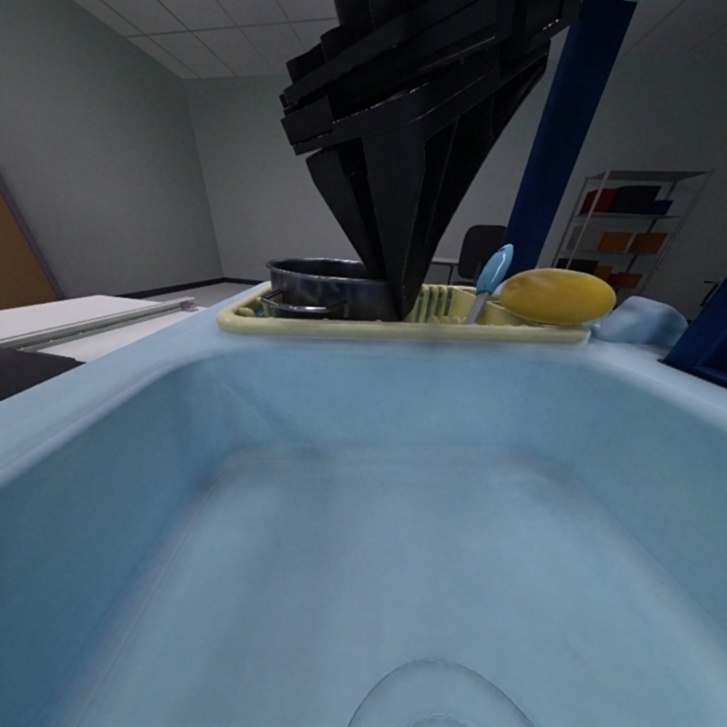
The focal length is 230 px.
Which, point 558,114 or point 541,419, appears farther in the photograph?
point 558,114

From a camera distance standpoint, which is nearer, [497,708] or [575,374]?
[497,708]

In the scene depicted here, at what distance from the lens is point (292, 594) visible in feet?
0.245

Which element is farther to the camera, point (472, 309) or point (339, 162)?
point (472, 309)

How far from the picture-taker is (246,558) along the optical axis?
8.2 centimetres

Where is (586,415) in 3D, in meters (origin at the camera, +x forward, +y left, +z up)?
(0.101, -0.096, -0.022)

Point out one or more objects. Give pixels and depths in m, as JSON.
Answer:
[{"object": "yellow dish rack", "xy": [537, 333], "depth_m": 0.110}, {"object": "spoon", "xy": [491, 274], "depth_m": 0.169}, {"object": "yellow toy food", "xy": [561, 303], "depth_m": 0.111}]

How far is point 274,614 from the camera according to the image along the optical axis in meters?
0.070

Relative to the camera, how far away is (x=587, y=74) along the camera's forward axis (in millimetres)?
159

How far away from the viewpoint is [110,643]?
0.060 meters

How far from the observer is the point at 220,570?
79 mm

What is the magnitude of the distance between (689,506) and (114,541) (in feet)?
0.549

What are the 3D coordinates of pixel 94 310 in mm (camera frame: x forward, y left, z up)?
(453, 522, 104)

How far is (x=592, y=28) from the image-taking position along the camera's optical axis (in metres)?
0.149

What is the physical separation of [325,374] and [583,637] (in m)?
0.117

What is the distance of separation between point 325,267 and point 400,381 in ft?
0.423

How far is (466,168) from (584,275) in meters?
0.077

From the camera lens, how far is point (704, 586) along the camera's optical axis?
2.67 inches
